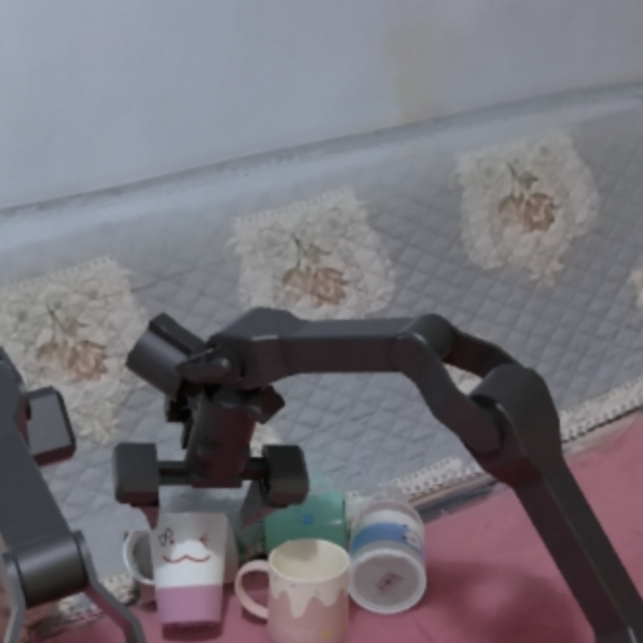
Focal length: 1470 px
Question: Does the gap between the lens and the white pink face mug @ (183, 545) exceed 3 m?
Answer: No.

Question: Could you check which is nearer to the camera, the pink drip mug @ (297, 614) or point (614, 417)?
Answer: pink drip mug @ (297, 614)

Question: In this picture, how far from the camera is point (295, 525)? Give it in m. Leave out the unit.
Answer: 1.60

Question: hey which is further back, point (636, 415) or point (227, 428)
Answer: point (636, 415)

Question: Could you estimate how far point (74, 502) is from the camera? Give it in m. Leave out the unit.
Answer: 1.65

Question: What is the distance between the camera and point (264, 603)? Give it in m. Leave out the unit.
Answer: 1.58

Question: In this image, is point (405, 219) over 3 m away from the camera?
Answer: No.

